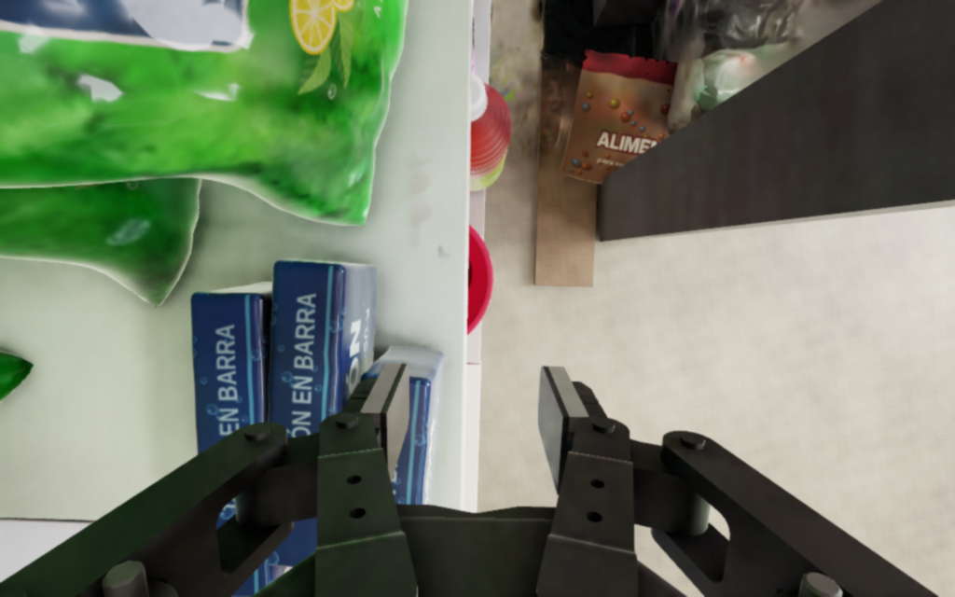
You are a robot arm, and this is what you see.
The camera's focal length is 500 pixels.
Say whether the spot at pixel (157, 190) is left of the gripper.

Yes.

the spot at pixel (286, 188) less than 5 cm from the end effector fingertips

No.

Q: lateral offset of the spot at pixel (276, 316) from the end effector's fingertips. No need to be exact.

About 7 cm left.

